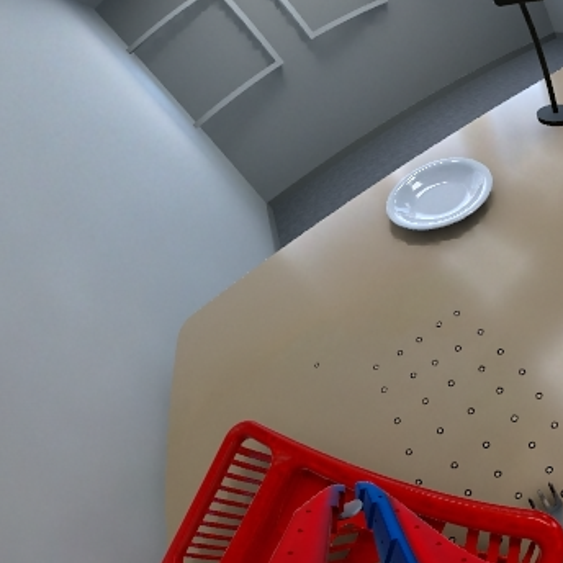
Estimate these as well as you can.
Can you tell me the distance from the gripper's fingers to the red dish rack at (x=275, y=496)? Use a full sentence.
=> Distance from the claw tips to the red dish rack at (x=275, y=496) is estimated at 14.0 cm.
how far the grey fork from gripper fingers
Use a full sentence.
=> The grey fork is located 19.5 cm from the end effector's fingertips.
Lateral offset direction of the white plate at (x=413, y=200) relative to the TCP: left or right? Use a full sentence.
=> With the gripper as reference, the white plate at (x=413, y=200) sits to the right.
How far should I advance the hand so its fingertips are level with the white plate at (x=413, y=200)? Use a full sentence.
=> The along-axis distance from the fingertips to the white plate at (x=413, y=200) works out to 34.2 cm.
